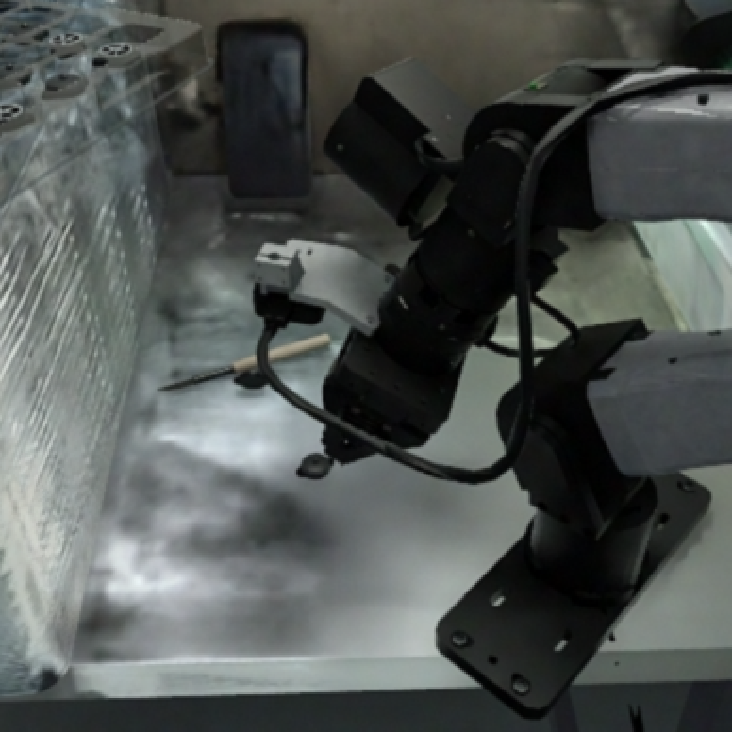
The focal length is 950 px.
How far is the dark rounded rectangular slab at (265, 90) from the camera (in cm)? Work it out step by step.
Physical size ≈ 17.0 cm
Edges: (262, 17), (270, 197)
Size in the image = √((270 - 262)² + (197 - 17)²) = 180 px
Distance from the camera = focal length × physical size / size in the image = 950 × 17.0 / 180 = 89.7 cm
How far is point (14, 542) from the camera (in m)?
0.44
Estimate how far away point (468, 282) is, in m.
0.48
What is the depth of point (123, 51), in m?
0.50
